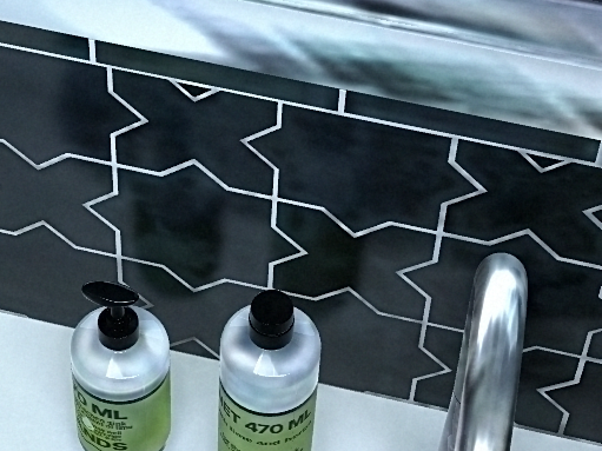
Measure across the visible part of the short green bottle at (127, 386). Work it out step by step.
Actual size ≈ 6.6 cm
Endpoints: (73, 389), (170, 385)
Apparent size = √((170 - 73)² + (389 - 385)²) = 97 px
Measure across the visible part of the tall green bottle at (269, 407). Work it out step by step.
Actual size ≈ 6.3 cm
Endpoints: (219, 405), (315, 410)
Apparent size = √((315 - 219)² + (410 - 405)²) = 96 px
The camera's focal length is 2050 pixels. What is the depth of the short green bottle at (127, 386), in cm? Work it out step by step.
Distance = focal length · actual size / apparent size = 2050 · 6.6 / 97 = 139.5 cm
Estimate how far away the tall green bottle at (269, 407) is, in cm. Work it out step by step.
Distance = focal length · actual size / apparent size = 2050 · 6.3 / 96 = 134.5 cm
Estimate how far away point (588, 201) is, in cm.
123.2
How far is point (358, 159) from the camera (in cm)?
125.8
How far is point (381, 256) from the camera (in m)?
1.33
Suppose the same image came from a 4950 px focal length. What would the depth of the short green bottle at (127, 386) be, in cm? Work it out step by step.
Distance = focal length · actual size / apparent size = 4950 · 6.6 / 97 = 336.8 cm
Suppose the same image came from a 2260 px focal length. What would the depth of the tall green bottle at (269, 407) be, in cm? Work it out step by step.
Distance = focal length · actual size / apparent size = 2260 · 6.3 / 96 = 148.3 cm
